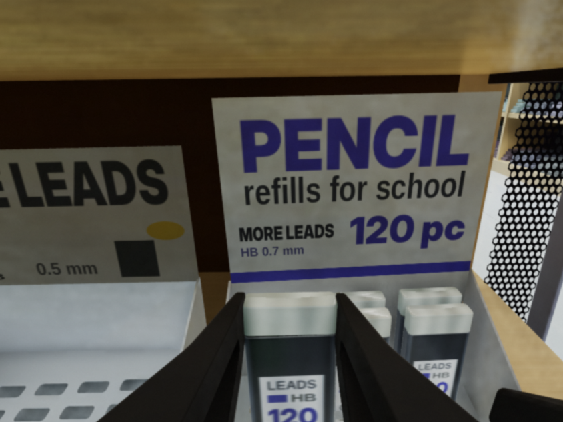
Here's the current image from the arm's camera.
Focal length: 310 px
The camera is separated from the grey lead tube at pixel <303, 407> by 11.8 centimetres.
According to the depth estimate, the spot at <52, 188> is 18.2 centimetres from the camera.
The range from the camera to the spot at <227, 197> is 14.9 centimetres.
